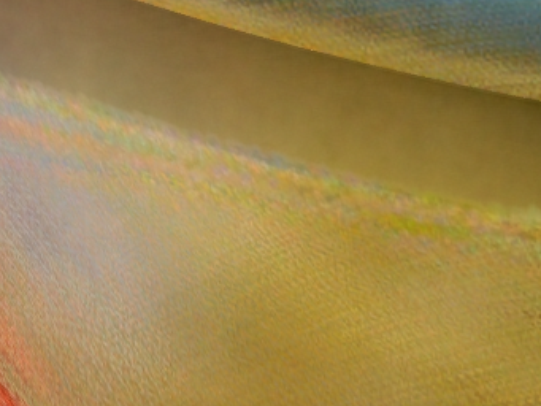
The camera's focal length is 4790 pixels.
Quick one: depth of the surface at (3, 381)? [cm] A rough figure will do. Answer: 55
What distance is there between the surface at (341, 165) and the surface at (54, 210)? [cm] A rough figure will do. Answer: 5
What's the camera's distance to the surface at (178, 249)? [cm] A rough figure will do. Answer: 50
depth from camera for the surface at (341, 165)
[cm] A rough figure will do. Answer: 48
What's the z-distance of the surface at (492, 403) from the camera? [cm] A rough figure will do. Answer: 49
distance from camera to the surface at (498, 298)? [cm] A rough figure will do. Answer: 48
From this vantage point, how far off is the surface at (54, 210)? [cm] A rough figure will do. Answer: 52
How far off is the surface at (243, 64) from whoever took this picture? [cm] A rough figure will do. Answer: 48
